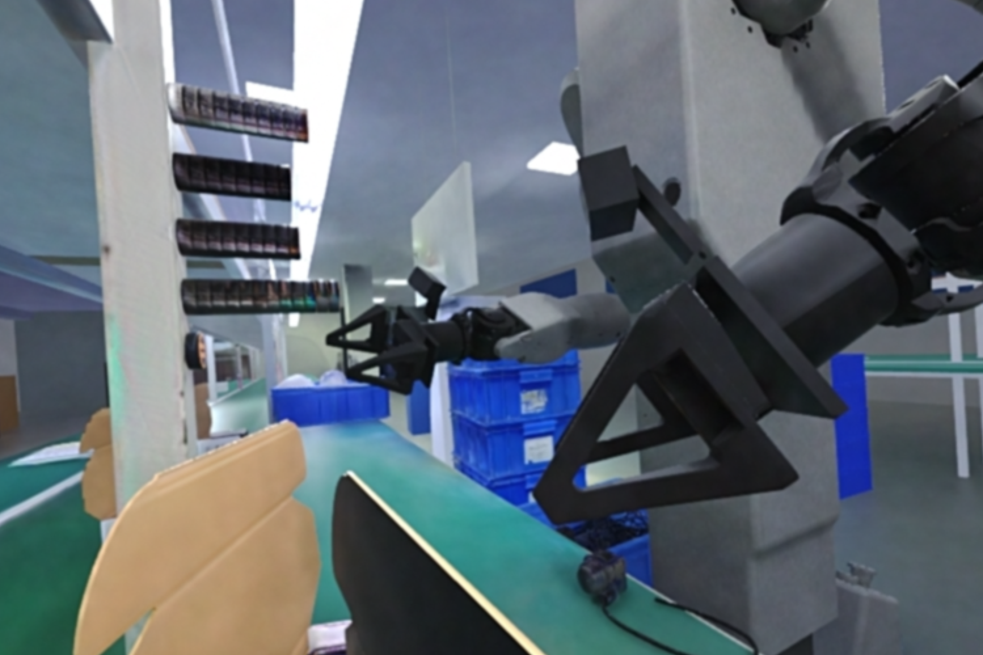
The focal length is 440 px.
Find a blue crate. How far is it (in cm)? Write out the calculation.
Position in the image: (494, 391)
Endpoints: (513, 367), (516, 420)
Size in the image = sqrt((516 - 513)^2 + (420 - 367)^2) = 53 px
Actual size ≈ 17.0 cm
Depth = focal length * actual size / size in the image = 440 * 17.0 / 53 = 141.1 cm
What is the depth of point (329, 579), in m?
0.583
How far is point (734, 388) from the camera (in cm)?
13.1
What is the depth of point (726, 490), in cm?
13.4
